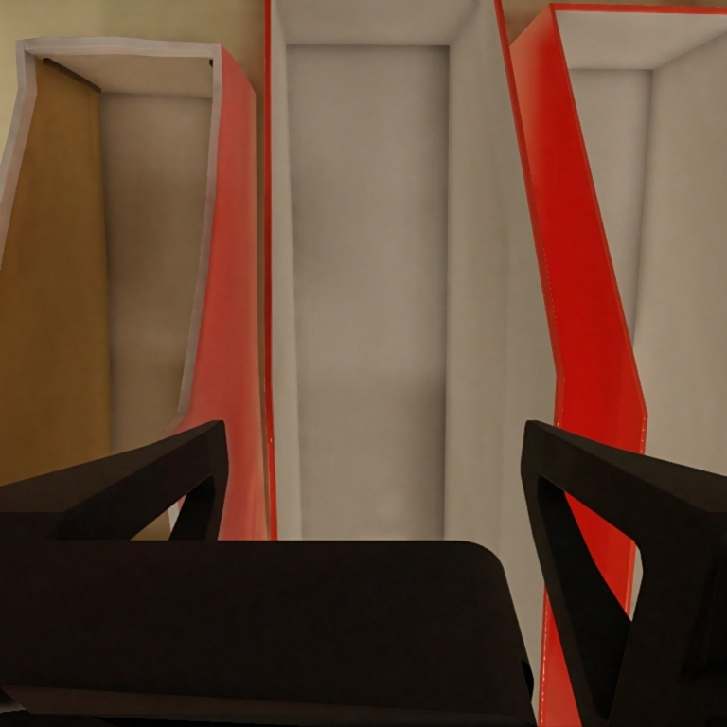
Which is closest to the camera between the spot at pixel (685, 211) and the spot at pixel (303, 614)?
the spot at pixel (303, 614)
I'm wondering how far the spot at pixel (685, 211) is from the spot at pixel (303, 614).
17.0 inches
What's the camera's distance to the spot at pixel (342, 212)?
18.4 inches
How far would I have to move to get from the spot at pixel (342, 278) to the spot at pixel (242, 673) in a straight line?
16.8 inches
